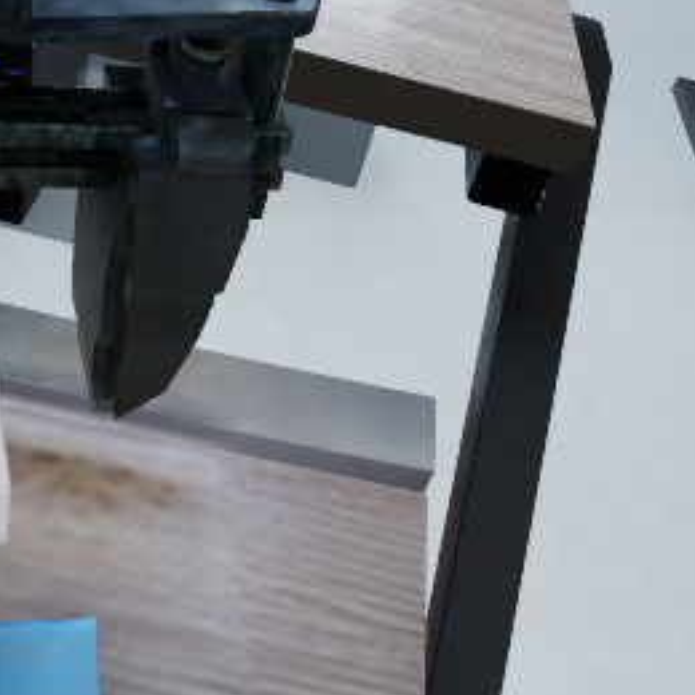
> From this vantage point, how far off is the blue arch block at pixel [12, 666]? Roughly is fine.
Close to 0.22 m.
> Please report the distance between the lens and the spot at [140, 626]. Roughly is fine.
Somewhere near 0.27 m.
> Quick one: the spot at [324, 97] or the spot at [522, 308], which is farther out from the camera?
The farther one is the spot at [522, 308].
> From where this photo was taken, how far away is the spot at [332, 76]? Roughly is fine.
The spot at [332, 76] sits about 0.24 m away.
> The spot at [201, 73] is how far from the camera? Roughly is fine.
The depth is 0.13 m.
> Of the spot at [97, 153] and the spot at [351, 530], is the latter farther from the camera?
yes
